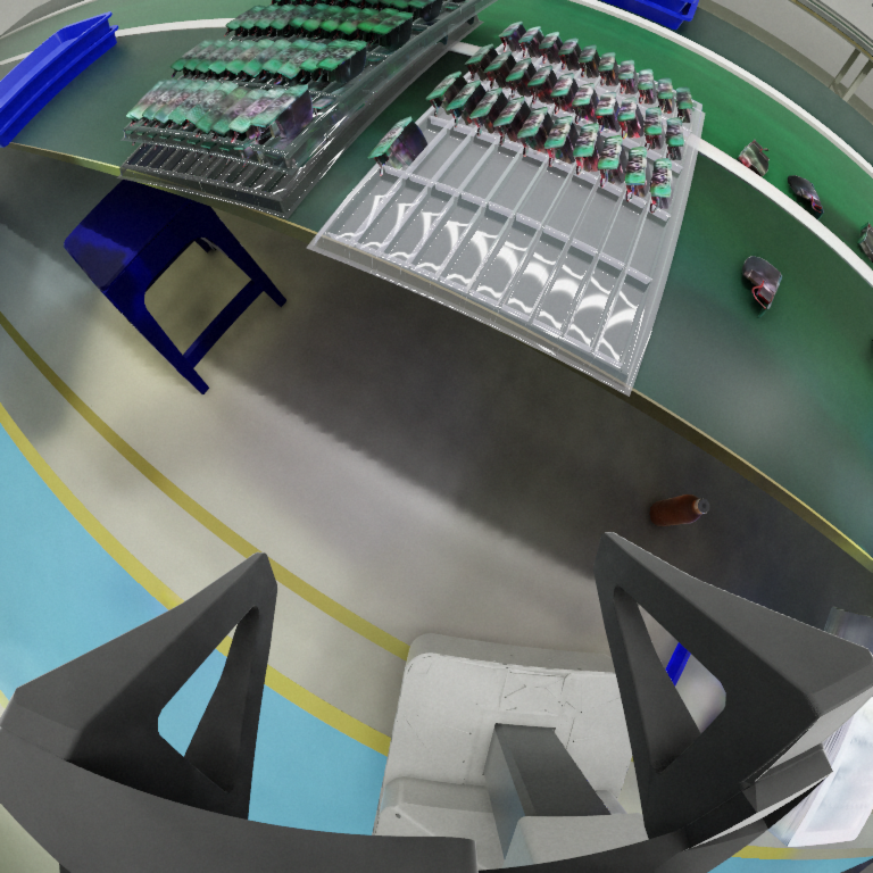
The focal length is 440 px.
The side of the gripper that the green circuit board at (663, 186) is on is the right.
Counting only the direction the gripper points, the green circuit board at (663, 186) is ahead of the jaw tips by 35 centimetres.
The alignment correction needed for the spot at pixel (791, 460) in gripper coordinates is 36 centimetres right and 10 centimetres down.
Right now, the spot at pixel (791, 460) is 43 centimetres from the gripper tips.
